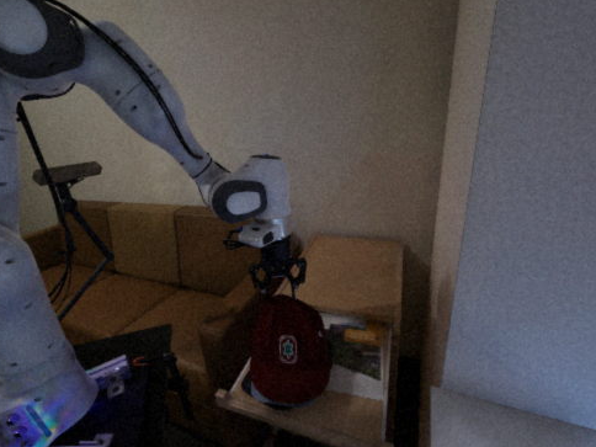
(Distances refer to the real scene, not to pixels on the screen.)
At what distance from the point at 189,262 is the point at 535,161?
1.517 m

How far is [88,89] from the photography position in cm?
167.1

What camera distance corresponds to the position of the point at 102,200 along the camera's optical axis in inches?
77.95

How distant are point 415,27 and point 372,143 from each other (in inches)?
15.39

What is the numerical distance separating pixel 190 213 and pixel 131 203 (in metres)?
0.591

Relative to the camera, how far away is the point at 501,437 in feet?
1.724

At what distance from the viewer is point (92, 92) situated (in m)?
1.668

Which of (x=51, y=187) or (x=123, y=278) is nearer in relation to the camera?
(x=51, y=187)

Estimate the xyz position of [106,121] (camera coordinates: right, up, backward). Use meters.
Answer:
(-1.170, 0.622, -1.708)

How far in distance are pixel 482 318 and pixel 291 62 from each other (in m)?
1.132

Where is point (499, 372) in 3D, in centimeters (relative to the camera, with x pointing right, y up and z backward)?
(34.5, -26.1, -56.2)

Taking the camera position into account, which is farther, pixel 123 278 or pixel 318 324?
pixel 123 278

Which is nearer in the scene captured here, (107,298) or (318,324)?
(318,324)

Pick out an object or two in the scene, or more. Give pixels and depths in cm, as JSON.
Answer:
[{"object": "brochure", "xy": [366, 365], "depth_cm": 76.9}, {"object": "dark red cap", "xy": [302, 368], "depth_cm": 67.3}, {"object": "open drawer", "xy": [352, 418], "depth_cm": 63.9}]

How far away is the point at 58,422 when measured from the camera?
47.6 centimetres

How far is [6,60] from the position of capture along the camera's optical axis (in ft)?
1.106

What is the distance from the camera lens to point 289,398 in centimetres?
61.8

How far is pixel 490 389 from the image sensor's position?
0.579 metres
